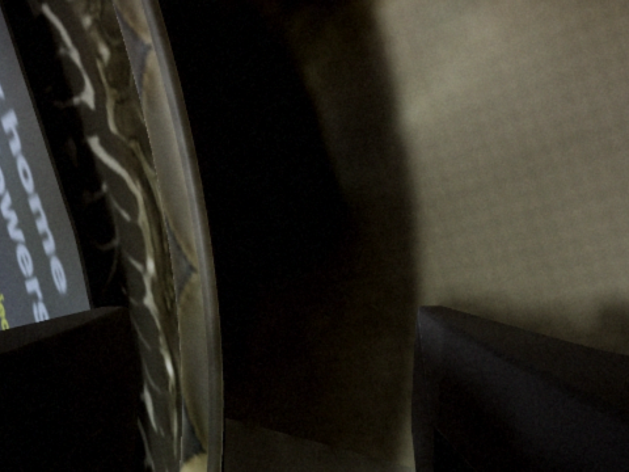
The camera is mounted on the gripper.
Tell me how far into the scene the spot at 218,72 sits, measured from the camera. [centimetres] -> 15.6
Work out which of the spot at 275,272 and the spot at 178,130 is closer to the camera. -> spot at 178,130
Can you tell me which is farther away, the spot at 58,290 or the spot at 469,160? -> spot at 58,290
